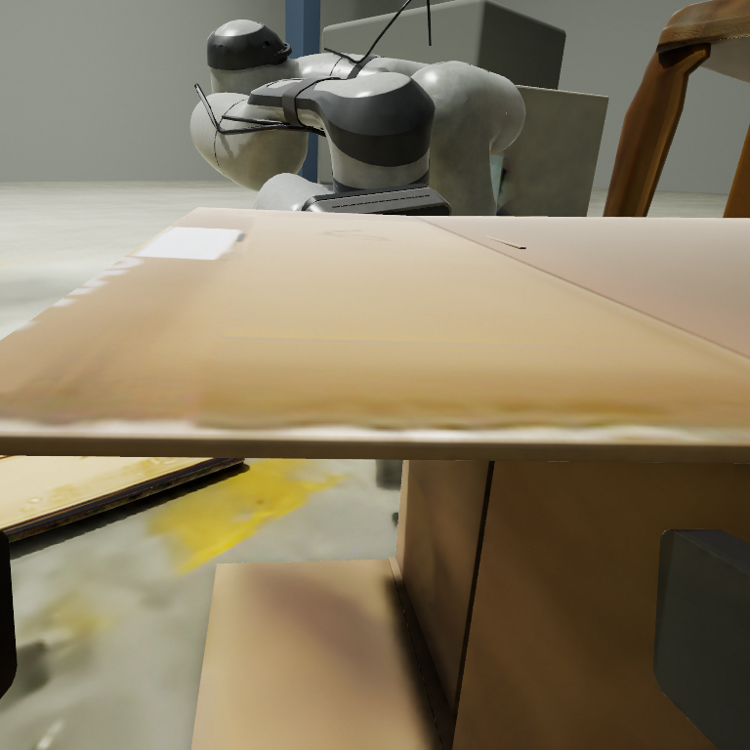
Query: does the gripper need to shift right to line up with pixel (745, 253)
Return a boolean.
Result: True
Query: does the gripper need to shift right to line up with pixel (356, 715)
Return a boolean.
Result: True
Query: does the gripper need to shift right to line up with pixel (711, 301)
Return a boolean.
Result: True
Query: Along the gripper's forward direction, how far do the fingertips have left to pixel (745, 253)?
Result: 13.6 centimetres
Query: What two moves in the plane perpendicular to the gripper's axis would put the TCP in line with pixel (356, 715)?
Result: Right: 2.5 centimetres, down: 18.4 centimetres
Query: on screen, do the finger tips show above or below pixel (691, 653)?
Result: Above
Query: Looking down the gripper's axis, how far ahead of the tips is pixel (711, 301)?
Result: 5.9 centimetres
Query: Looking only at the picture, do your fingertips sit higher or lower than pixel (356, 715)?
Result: Higher
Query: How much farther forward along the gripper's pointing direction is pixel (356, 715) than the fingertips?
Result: 20.0 centimetres
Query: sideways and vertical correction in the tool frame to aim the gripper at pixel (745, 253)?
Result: Right: 16.7 centimetres, up: 6.1 centimetres
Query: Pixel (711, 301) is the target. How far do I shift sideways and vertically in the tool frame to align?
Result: Right: 9.9 centimetres, up: 4.1 centimetres
